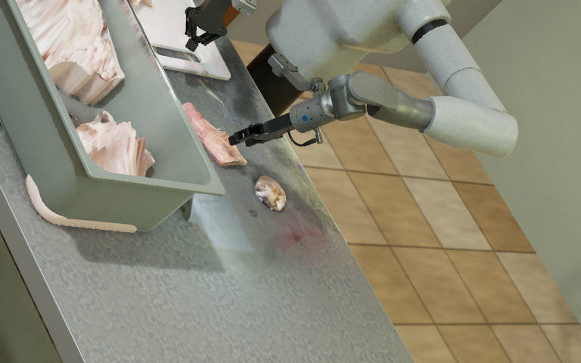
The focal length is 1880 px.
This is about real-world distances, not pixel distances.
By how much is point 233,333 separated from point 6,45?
0.64 meters

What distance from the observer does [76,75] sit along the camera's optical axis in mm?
3390

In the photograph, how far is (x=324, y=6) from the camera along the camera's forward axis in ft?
12.89

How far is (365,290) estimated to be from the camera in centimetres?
369.4

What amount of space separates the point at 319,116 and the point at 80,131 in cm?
48.4

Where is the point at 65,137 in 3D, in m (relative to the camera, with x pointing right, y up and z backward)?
(-0.371, 0.073, -3.093)

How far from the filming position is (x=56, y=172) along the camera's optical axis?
310.2 centimetres

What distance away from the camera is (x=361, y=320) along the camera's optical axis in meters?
3.61

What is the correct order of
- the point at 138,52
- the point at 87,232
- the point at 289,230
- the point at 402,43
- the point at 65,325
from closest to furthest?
the point at 65,325
the point at 87,232
the point at 138,52
the point at 289,230
the point at 402,43

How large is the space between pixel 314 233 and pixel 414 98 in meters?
0.36

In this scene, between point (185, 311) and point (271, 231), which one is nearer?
point (185, 311)

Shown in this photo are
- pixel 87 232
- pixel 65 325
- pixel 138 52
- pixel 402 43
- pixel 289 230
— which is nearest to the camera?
pixel 65 325

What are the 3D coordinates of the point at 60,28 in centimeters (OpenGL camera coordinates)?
(-41.3, 27.5, -336.7)

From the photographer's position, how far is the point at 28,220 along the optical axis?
10.177ft

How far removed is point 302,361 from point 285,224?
0.36m

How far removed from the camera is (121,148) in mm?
3262

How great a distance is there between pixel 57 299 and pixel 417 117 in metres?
0.86

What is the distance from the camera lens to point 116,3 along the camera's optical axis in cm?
346.8

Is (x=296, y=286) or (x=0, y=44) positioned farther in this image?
(x=296, y=286)

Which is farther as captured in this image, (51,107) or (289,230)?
(289,230)

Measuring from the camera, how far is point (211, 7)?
11.930 ft

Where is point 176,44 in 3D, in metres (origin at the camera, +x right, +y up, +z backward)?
(-0.230, 0.278, -3.795)

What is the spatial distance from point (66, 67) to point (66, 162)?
1.122 ft
